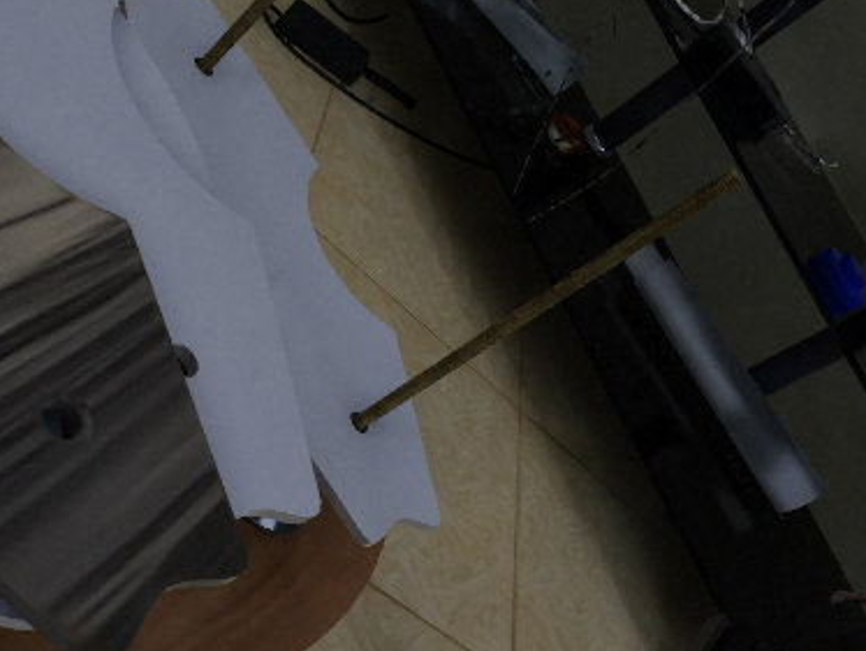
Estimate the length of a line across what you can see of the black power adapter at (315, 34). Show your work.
True size ≈ 9.9 cm
Edge pixels: (284, 11), (365, 73)
Size in pixels = √((365 − 284)² + (73 − 11)²) = 102 px
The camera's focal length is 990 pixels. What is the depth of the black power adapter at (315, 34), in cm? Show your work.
Depth = focal length × true size ÷ size in pixels = 990 × 9.9 ÷ 102 = 96.1 cm
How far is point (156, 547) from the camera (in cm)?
23.6
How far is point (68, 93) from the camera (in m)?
0.296
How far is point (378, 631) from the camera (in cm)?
65.3
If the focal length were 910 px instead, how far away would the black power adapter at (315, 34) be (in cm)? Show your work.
Depth = focal length × true size ÷ size in pixels = 910 × 9.9 ÷ 102 = 88.3 cm
